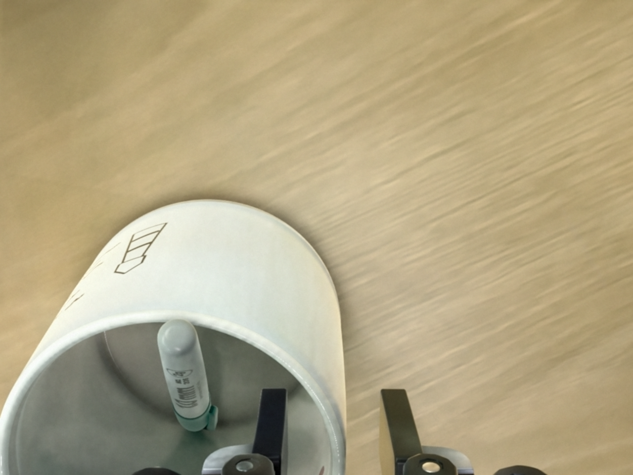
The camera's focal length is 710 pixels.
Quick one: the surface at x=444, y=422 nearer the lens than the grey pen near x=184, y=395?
Nope
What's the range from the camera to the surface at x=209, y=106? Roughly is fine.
It's 26 cm away.
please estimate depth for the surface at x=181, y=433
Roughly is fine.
It's 28 cm away.
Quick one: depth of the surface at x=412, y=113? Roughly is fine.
Maybe 26 cm.
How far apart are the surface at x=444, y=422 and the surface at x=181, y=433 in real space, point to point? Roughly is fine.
About 11 cm, straight-line.
